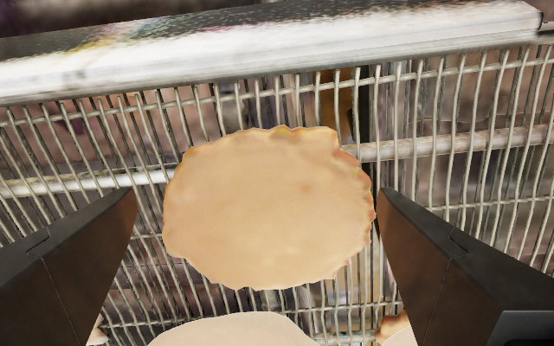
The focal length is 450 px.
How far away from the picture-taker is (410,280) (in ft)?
0.424

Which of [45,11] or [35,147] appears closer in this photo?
[45,11]

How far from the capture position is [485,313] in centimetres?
9.2

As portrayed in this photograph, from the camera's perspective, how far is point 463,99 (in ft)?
1.712

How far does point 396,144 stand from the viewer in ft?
0.591

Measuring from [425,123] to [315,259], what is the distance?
1.427 ft

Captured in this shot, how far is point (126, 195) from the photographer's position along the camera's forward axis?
14.9cm

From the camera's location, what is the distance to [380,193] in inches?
6.06

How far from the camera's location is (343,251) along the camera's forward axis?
0.205 m

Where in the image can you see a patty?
(234, 194)

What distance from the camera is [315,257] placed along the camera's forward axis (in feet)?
0.679

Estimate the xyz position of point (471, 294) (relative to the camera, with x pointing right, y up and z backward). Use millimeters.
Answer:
(41, -26, -97)

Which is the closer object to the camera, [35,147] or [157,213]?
[157,213]

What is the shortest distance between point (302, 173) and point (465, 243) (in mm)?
78

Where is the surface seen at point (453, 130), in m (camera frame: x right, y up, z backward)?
(0.069, 0.017, -0.176)

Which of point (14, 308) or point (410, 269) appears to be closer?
point (14, 308)

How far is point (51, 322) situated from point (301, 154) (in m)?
0.100

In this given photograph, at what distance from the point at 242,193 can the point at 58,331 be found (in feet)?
0.287
